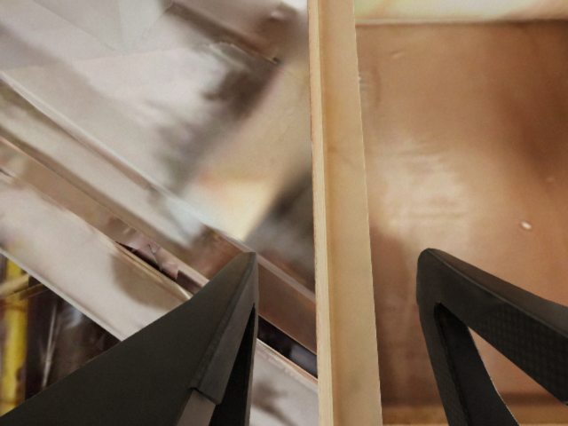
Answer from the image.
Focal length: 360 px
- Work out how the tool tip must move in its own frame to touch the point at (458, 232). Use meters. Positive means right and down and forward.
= [0.057, 0.018, 0.045]
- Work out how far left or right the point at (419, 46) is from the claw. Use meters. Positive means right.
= 0.050
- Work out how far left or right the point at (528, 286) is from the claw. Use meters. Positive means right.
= 0.082
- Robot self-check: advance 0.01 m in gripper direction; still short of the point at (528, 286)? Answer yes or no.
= Yes.
